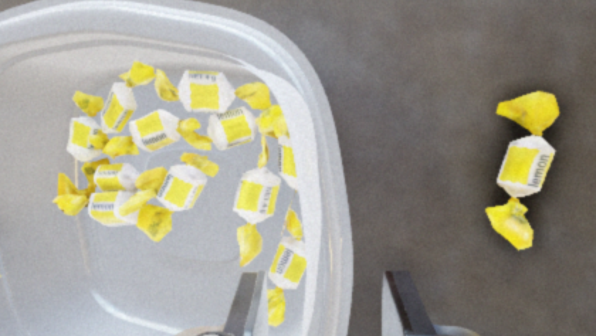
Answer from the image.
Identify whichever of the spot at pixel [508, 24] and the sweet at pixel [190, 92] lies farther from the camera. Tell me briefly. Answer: The sweet at pixel [190, 92].
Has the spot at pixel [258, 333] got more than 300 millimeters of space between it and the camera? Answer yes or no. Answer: no
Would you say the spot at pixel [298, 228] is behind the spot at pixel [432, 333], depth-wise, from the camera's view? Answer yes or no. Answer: yes
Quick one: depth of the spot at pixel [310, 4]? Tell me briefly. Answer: It's about 194 millimeters away.
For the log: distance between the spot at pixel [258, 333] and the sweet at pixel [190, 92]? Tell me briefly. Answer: 124 millimeters or so.
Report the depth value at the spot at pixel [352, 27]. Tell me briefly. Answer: I'd say 190 millimeters.
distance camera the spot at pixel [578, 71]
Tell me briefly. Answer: It's about 166 millimeters away.
